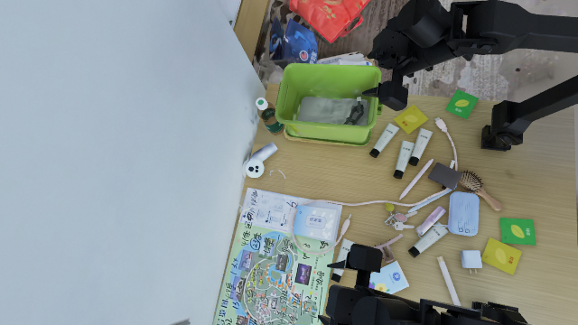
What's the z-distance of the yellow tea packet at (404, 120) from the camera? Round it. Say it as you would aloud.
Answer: Ninety-six centimetres.
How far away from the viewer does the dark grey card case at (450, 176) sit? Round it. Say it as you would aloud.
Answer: Eighty-seven centimetres.
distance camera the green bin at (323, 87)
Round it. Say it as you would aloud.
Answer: Ninety-seven centimetres.
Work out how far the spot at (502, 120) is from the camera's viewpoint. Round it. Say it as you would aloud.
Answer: Seventy-four centimetres.
